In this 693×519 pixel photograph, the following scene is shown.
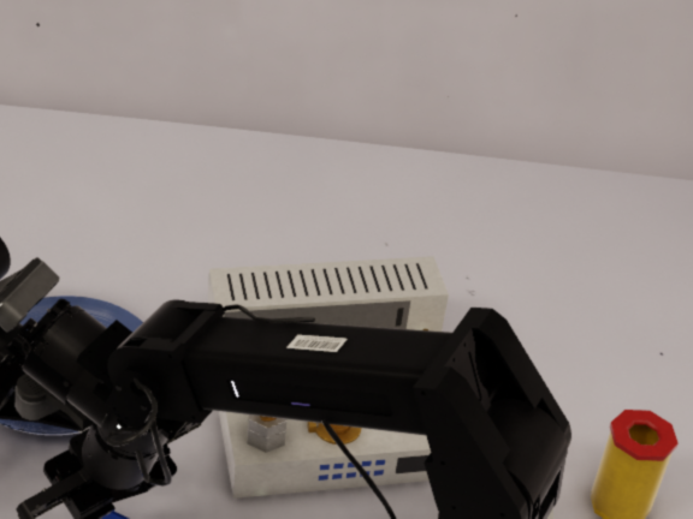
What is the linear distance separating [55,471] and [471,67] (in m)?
0.783

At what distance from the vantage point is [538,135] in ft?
5.343

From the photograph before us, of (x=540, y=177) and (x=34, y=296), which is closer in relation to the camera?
(x=34, y=296)

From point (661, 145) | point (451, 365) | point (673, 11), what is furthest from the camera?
point (661, 145)

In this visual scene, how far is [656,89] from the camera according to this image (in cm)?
157.6

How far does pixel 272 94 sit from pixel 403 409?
893 millimetres

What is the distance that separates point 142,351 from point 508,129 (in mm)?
860

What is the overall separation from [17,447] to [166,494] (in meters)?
0.150

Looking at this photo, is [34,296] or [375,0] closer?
[34,296]

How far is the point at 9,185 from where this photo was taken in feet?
4.965

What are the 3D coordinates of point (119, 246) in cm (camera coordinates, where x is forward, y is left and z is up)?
(144.5, 25.3, 1.4)

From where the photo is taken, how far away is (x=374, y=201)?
1556mm

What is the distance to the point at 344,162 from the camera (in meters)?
1.612

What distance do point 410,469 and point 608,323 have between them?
33.8 centimetres

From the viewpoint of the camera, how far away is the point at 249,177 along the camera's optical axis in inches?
61.82

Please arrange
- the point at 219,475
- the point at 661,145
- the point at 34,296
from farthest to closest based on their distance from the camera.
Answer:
the point at 661,145
the point at 219,475
the point at 34,296

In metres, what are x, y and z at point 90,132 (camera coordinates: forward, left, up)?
(1.613, 0.319, 0.158)

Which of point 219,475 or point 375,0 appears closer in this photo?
point 219,475

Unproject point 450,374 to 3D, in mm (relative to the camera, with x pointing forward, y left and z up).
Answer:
(750, -60, -66)

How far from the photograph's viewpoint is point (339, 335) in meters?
0.826

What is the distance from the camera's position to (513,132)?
162.9cm

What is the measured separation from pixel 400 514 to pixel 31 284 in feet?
1.281

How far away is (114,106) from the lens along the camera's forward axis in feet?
5.379
